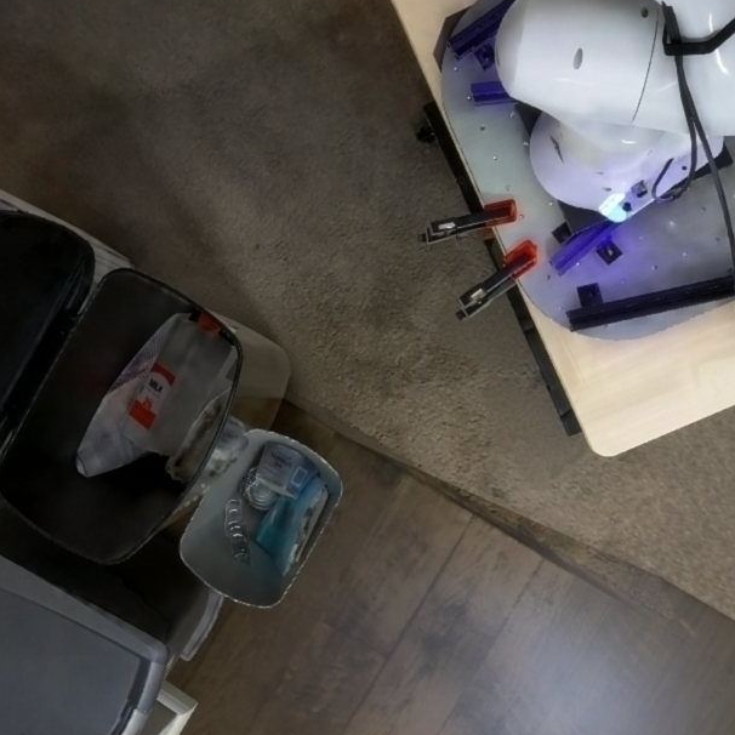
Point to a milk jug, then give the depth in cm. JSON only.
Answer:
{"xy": [176, 369], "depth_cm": 180.1}

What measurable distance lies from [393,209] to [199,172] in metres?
0.391

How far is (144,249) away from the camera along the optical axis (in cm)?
212.9

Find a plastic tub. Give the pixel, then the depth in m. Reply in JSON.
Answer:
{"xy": [283, 477], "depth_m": 1.946}

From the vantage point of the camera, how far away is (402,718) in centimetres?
205.5

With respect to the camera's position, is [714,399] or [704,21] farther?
[714,399]

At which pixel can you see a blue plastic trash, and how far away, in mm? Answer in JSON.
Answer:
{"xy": [285, 543], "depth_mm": 1964}

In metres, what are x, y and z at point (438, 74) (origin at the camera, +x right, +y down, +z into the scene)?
(0.088, -0.363, 1.341)

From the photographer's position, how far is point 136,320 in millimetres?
1707

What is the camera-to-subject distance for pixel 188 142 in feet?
6.986

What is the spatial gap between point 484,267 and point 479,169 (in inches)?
29.90

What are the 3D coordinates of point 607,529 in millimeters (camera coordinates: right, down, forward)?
(451, 305, 2039)

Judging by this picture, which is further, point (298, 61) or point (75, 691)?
point (298, 61)

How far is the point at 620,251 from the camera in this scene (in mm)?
1302

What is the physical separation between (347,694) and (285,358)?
65.5 centimetres

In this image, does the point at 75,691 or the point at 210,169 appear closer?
the point at 75,691

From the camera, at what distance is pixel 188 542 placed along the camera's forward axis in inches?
71.60

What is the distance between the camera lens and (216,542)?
6.371 ft

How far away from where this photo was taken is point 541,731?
6.674 feet

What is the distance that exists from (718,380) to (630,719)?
38.02 inches
